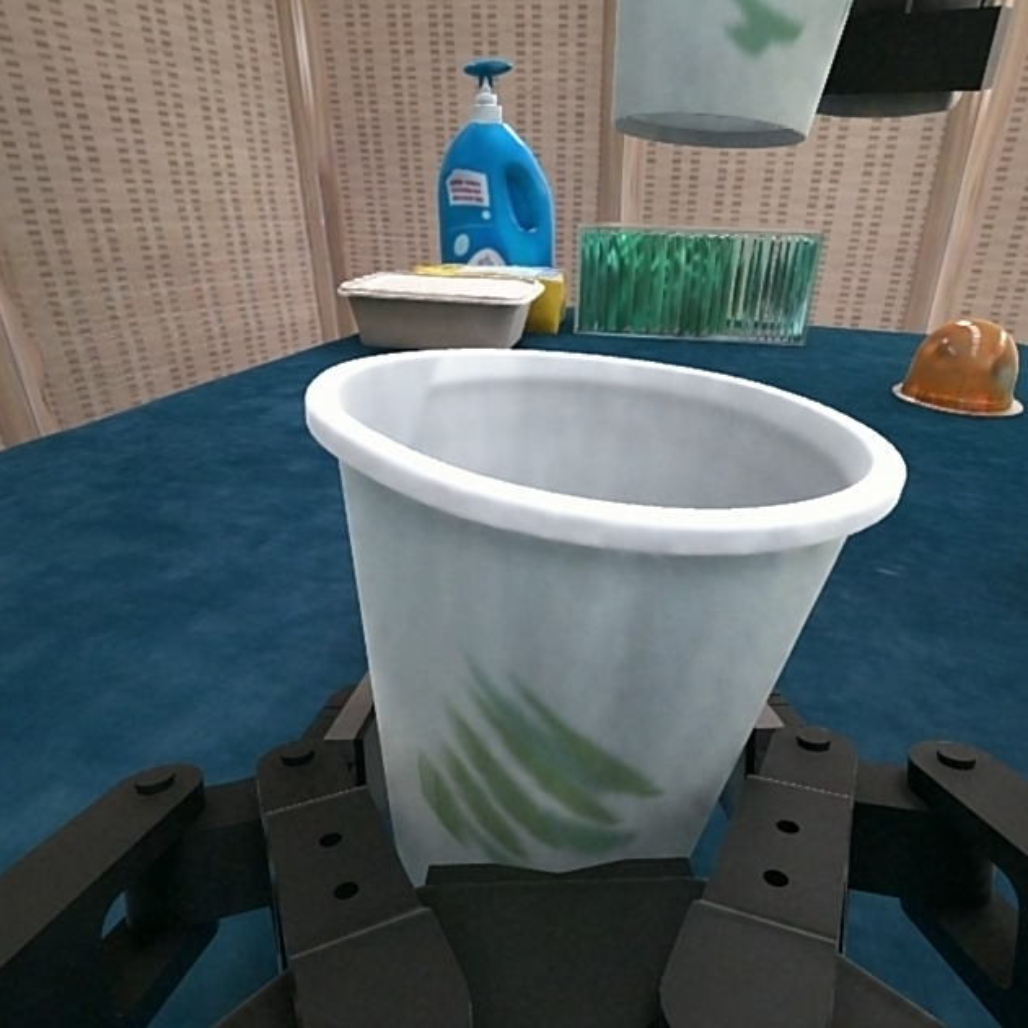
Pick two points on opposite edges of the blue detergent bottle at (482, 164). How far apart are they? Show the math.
Physical size: about 11.1 cm
Edges: (441, 164), (537, 164)
Size in pixels = 537 - 441 = 96 px
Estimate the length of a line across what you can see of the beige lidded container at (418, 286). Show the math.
Physical size: about 18.5 cm
Edges: (342, 283), (542, 292)
Size in pixels = sqrt((542 - 342)^2 + (292 - 283)^2) = 200 px
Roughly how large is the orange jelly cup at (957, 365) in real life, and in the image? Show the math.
Physical size: about 6.8 cm
Edges: (957, 320), (957, 411)
Size in pixels = 411 - 320 = 91 px
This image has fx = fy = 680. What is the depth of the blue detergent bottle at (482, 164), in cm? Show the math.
Distance from the camera = focal length * physical size / size in pixels = 680 * 11.1 / 96 = 78.6 cm
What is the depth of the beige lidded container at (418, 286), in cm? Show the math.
Distance from the camera = focal length * physical size / size in pixels = 680 * 18.5 / 200 = 62.9 cm
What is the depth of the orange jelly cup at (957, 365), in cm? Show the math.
Distance from the camera = focal length * physical size / size in pixels = 680 * 6.8 / 91 = 50.8 cm
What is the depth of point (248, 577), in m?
0.269
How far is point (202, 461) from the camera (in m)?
0.377
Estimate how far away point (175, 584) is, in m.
0.264
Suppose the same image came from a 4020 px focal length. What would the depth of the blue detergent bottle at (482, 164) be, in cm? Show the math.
Distance from the camera = focal length * physical size / size in pixels = 4020 * 11.1 / 96 = 464.8 cm
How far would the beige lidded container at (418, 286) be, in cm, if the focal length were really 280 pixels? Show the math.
Distance from the camera = focal length * physical size / size in pixels = 280 * 18.5 / 200 = 25.9 cm
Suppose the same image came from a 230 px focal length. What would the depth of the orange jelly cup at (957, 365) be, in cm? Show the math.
Distance from the camera = focal length * physical size / size in pixels = 230 * 6.8 / 91 = 17.2 cm
